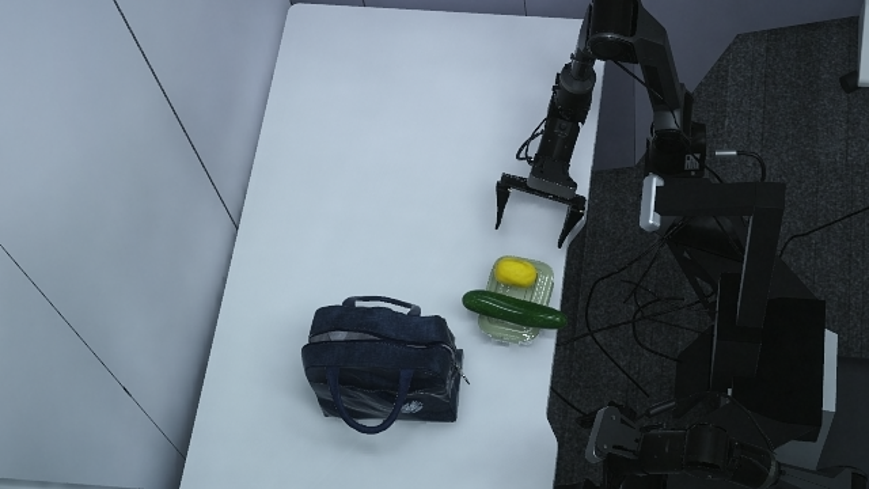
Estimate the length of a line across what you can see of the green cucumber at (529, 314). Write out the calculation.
Real size ≈ 17.2 cm
Edge pixels: (463, 297), (566, 324)
Size in pixels = √((566 - 463)² + (324 - 297)²) = 106 px
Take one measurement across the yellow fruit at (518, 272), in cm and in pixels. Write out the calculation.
Real size ≈ 6.8 cm
Edge pixels: (495, 267), (536, 277)
Size in pixels = √((536 - 495)² + (277 - 267)²) = 42 px
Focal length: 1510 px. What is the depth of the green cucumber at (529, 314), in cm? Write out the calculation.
Depth = focal length × real size / size in pixels = 1510 × 17.2 / 106 = 245.0 cm
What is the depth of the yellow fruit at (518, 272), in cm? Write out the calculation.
Depth = focal length × real size / size in pixels = 1510 × 6.8 / 42 = 244.5 cm
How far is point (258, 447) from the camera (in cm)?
247.2
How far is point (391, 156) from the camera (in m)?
2.680
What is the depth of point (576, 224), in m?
2.578
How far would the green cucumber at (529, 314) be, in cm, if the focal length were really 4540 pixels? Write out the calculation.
Depth = focal length × real size / size in pixels = 4540 × 17.2 / 106 = 736.7 cm
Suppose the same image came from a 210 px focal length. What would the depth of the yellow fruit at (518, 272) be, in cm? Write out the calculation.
Depth = focal length × real size / size in pixels = 210 × 6.8 / 42 = 34.0 cm
